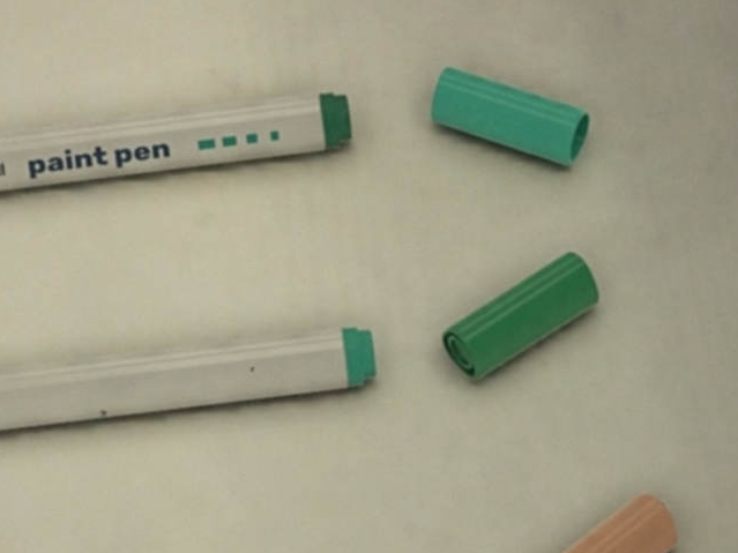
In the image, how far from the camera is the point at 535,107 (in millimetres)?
830

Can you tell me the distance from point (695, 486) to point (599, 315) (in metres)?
0.045

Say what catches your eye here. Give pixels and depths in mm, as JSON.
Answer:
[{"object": "teal cap", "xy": [511, 111], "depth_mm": 831}, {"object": "white paint pen", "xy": [355, 353], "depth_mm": 797}, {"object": "green cap", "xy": [516, 329], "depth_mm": 800}, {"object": "salmon cap", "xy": [649, 539], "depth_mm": 768}]

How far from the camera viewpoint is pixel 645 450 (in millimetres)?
793

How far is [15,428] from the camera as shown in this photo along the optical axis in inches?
31.54

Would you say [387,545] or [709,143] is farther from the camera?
[709,143]

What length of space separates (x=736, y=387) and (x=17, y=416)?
0.464 ft

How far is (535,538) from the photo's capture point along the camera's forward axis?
0.782m

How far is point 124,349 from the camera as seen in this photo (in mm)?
812

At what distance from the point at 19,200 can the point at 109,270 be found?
0.027 m

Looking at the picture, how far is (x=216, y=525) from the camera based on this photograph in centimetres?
78.6

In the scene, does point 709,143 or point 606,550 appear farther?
point 709,143

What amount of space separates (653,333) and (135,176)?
4.46 inches

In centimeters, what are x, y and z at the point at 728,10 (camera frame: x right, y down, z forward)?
(7.6, -5.6, 86.1)

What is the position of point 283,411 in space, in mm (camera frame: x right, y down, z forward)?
(-17, 27, 802)

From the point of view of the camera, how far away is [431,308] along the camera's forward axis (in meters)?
0.816

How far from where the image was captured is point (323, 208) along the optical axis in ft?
2.730
